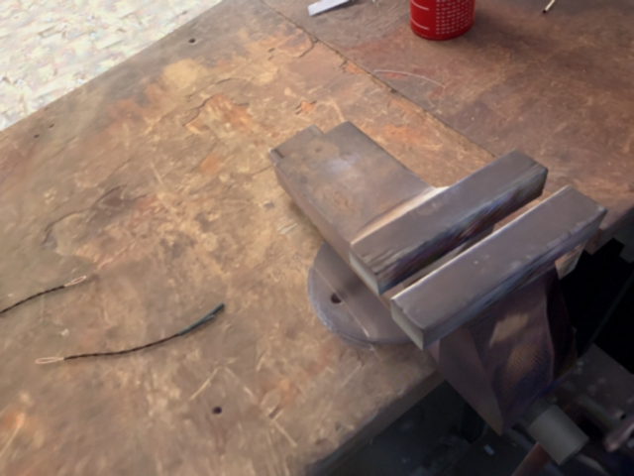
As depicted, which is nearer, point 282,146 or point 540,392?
point 540,392

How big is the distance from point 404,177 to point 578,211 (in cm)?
11.6

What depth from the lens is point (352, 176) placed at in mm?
335

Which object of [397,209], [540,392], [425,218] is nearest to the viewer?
[425,218]

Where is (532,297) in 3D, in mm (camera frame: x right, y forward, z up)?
(101, 241, -28)

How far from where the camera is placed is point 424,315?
21.4 centimetres

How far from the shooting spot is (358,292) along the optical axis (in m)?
0.364

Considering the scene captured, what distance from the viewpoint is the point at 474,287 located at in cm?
21.7

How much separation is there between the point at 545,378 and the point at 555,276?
58mm

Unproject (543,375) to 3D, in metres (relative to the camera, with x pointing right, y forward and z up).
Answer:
(0.115, 0.262, -0.070)

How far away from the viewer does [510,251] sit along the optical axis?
22.5cm

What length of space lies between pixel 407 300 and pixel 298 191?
0.142 meters

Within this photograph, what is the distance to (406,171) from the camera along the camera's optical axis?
0.328 metres

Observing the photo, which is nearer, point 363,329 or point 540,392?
point 540,392

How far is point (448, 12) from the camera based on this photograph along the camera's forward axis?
1.608 ft

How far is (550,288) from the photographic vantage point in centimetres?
24.4

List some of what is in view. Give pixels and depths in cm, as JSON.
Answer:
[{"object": "wire", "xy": [195, 323], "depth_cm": 37.6}, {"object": "bench vice", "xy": [365, 223], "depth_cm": 30.9}]

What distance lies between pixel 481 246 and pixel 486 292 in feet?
0.077
